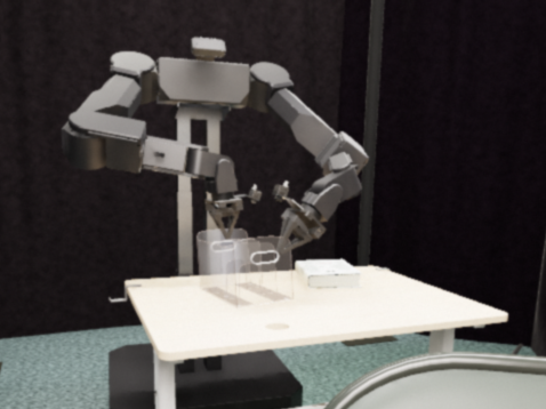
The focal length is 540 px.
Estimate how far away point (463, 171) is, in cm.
286.4
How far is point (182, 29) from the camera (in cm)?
286.9
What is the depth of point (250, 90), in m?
1.61
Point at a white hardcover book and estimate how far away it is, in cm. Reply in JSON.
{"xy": [332, 279], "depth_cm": 143.6}
